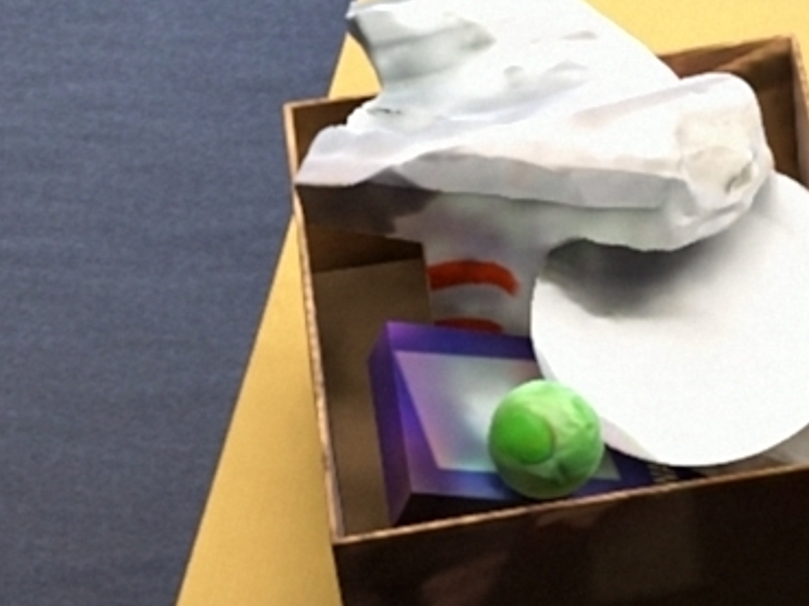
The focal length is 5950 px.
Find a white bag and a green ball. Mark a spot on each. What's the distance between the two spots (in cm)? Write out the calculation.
White bag: at (459, 171), depth: about 407.8 cm
Green ball: at (528, 430), depth: about 397.3 cm
Gap across the image: about 17.6 cm
Depth gap = 407.8 - 397.3 = 10.5 cm
Distance = sqrt(gap across the image^2 + depth gap^2) = sqrt(17.6^2 + 10.5^2) = 20.5 cm
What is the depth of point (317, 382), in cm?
407.1
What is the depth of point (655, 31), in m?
4.769
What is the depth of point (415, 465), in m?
3.991
